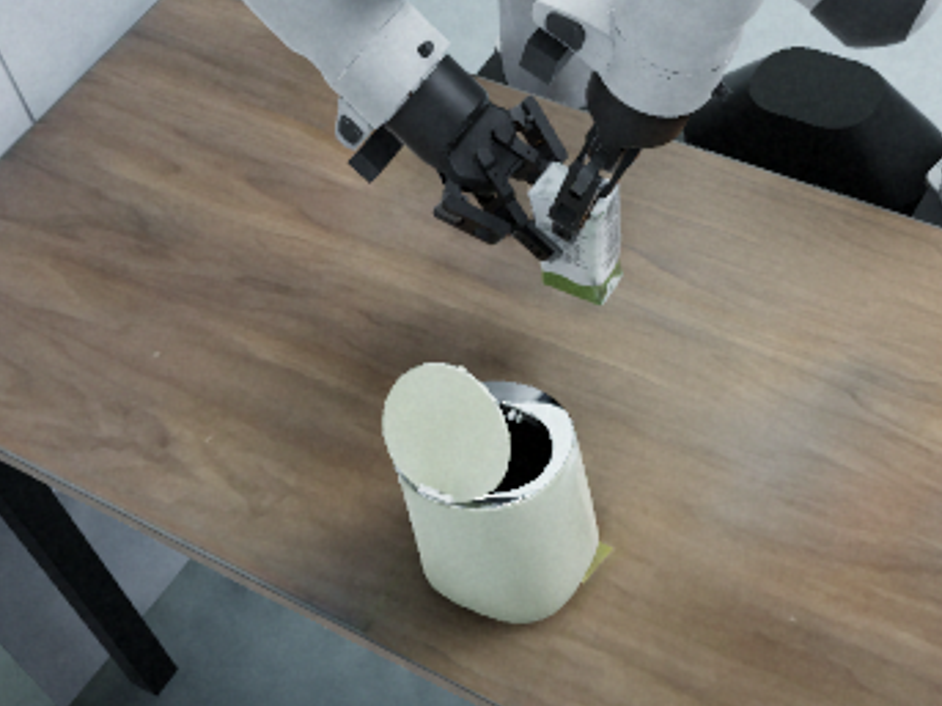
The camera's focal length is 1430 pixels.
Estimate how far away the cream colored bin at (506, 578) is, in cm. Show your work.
Real size ≈ 13.3 cm
Opposite edges: (414, 528), (587, 479)
Size in pixels = √((587 − 414)² + (528 − 479)²) = 180 px
Depth = focal length × real size ÷ size in pixels = 1430 × 13.3 ÷ 180 = 105.7 cm
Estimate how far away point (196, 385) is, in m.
1.286
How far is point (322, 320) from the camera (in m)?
1.310
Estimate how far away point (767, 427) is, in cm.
118.9
